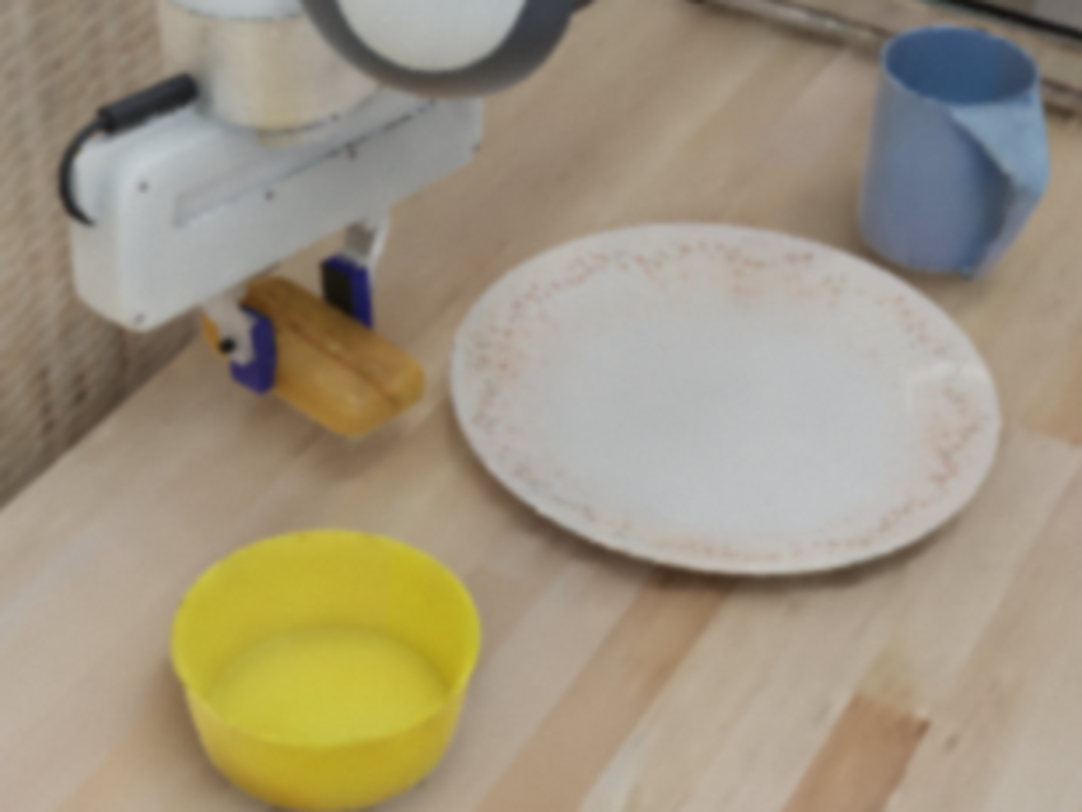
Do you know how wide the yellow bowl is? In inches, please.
4.5 inches.
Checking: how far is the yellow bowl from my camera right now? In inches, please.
35.4 inches.
